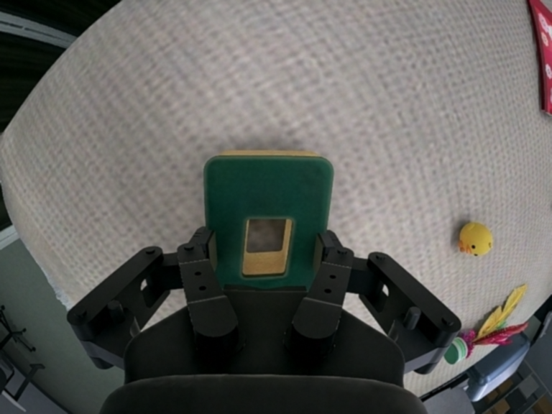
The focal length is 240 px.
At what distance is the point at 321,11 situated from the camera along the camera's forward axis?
0.131 meters

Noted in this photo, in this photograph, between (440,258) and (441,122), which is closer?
(441,122)

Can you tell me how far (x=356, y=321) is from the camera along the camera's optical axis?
0.224 feet

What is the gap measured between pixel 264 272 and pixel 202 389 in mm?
125

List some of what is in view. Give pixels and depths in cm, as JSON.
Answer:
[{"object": "yellow duck", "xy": [478, 241], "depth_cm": 16.3}, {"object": "colourful feather shuttlecock", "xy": [485, 334], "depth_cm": 23.8}]

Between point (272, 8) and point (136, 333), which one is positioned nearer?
point (136, 333)

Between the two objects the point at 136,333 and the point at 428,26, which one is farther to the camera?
the point at 428,26

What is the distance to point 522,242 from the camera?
0.684 feet

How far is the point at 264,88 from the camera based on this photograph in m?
0.150

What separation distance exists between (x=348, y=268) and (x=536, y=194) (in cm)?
33.8

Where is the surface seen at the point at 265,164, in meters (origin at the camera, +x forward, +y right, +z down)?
(0.121, -0.005, -0.021)

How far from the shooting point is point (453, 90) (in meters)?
0.150

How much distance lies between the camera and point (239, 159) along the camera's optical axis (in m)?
0.119

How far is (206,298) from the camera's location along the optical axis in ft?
0.224

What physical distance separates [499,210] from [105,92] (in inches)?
15.85

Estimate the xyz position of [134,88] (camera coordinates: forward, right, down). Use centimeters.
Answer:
(14.4, -10.6, -8.8)

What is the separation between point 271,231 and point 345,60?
5.49 inches

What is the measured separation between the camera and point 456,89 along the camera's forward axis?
15.0 centimetres
